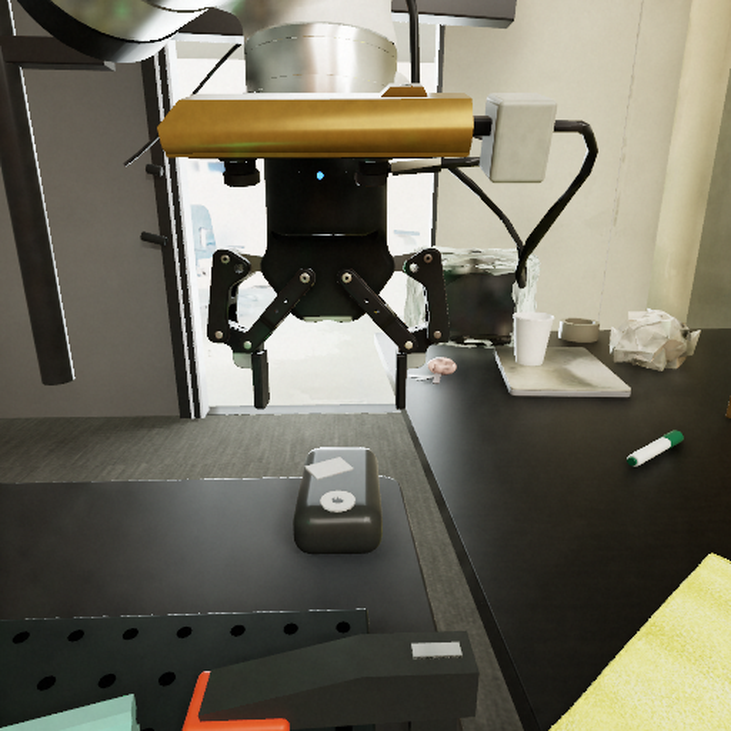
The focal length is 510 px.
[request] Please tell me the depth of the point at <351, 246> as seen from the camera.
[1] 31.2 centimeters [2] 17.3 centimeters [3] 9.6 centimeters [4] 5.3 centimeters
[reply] 1
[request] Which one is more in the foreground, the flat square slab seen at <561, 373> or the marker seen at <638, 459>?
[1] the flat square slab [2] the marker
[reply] 2
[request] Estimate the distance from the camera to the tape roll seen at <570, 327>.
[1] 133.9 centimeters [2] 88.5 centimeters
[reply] 1
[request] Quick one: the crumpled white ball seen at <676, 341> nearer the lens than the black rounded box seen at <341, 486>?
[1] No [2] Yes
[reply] 1
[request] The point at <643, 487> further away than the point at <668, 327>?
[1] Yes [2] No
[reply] 2
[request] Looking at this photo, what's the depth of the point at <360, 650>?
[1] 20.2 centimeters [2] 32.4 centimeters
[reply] 1
